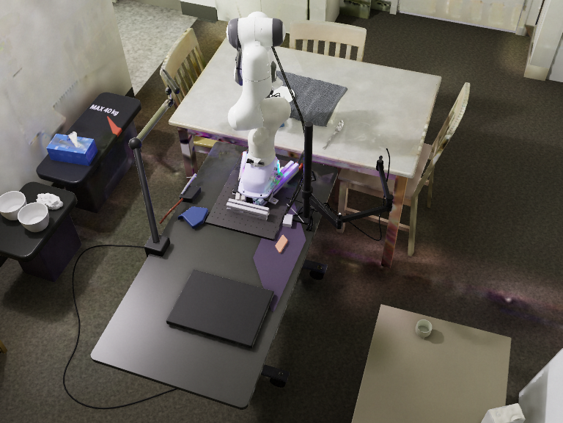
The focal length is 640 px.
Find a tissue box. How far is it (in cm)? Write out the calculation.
Position in the image: (59, 151)
Edges: (49, 143), (97, 151)
Size in pixels = √((97 - 49)² + (151 - 143)²) = 49 px
Physical size ≈ 24.9 cm
Depth = focal length · physical size / size in pixels = 640 · 24.9 / 49 = 325.2 cm
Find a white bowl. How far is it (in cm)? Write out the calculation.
Position in the image: (35, 211)
Edges: (17, 217), (49, 217)
Size in pixels = 49 - 17 = 32 px
Physical size ≈ 14.8 cm
Depth = focal length · physical size / size in pixels = 640 · 14.8 / 32 = 296.0 cm
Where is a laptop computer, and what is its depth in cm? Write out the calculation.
Position in the image: (212, 295)
Edges: (178, 295), (263, 320)
Size in pixels = √((263 - 178)² + (320 - 295)²) = 89 px
Physical size ≈ 34.2 cm
Depth = focal length · physical size / size in pixels = 640 · 34.2 / 89 = 245.9 cm
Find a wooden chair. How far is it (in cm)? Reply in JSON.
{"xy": [463, 98], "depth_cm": 296.4}
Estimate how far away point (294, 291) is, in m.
3.337
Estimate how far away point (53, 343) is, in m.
3.159
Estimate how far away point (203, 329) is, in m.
2.333
